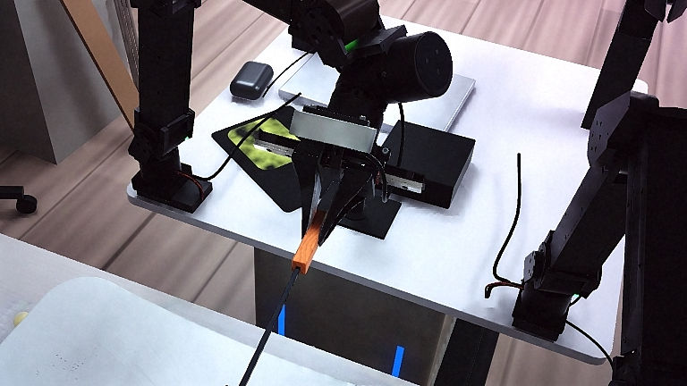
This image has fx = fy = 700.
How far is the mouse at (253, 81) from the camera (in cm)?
135.5
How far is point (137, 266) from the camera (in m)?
1.985
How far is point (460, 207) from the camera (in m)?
1.128
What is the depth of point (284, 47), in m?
1.463
